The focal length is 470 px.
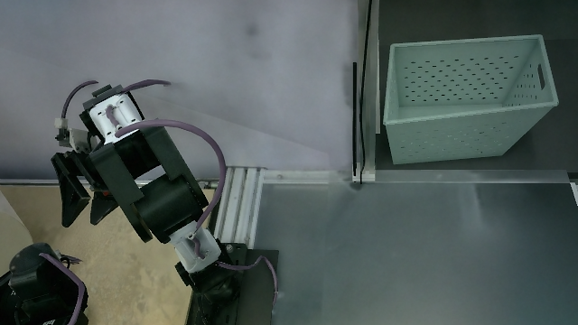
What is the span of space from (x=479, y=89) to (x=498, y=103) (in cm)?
6.3

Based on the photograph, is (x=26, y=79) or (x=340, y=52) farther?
(x=26, y=79)

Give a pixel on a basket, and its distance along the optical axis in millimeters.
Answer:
(424, 142), 972 millimeters

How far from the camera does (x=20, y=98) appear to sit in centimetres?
96.0

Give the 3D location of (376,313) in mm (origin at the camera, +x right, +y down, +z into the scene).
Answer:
(157, 272, 848)

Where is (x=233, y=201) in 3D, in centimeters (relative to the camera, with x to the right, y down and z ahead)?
(-12.2, 8.6, 103.6)

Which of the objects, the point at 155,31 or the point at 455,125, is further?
the point at 455,125

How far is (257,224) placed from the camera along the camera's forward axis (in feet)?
3.248

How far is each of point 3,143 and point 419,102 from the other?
3.214 feet

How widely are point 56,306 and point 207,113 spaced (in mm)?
449

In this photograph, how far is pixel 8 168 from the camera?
1.174 metres

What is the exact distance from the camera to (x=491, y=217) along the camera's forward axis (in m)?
0.931

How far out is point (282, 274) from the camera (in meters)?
0.915

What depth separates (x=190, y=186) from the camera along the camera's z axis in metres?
0.570

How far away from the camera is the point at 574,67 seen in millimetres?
1158

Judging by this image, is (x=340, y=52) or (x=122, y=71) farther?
(x=122, y=71)

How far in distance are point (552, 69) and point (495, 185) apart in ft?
1.327

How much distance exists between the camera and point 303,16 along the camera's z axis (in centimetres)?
74.4
